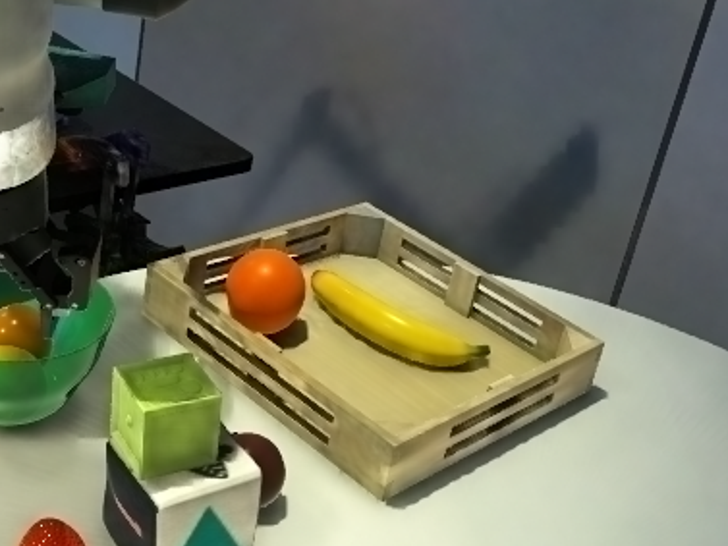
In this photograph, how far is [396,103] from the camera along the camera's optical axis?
209.7 cm

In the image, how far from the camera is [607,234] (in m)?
1.86

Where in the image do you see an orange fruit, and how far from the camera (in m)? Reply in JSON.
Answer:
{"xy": [252, 296], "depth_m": 1.034}

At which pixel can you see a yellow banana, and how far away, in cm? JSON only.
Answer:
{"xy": [365, 311], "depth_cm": 108.5}

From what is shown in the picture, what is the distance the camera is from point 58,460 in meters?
0.88

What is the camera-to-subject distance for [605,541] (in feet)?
3.04

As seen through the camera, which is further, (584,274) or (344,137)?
(344,137)

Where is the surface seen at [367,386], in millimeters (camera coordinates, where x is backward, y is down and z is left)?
(-1034, 96, -3)

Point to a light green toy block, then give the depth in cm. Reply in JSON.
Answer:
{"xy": [170, 390], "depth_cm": 76.7}

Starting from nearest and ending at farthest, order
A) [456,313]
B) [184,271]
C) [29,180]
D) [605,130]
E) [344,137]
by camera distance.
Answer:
[29,180], [184,271], [456,313], [605,130], [344,137]

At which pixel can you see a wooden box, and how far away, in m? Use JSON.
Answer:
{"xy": [420, 435], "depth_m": 0.907}

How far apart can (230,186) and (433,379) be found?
4.817 ft

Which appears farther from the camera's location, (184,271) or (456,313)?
(456,313)

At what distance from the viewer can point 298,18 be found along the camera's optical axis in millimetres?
2219

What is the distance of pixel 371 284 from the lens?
3.911ft

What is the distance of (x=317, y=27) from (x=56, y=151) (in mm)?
1040

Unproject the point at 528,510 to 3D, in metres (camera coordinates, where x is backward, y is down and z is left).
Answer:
(-0.940, 0.181, -0.125)

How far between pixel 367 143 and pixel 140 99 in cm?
78.7

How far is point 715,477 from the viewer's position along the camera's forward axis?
102.7 cm

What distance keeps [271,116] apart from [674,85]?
874 millimetres

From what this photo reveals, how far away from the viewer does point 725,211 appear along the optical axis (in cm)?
171.3

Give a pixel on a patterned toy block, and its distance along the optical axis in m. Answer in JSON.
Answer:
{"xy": [223, 496], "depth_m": 0.781}
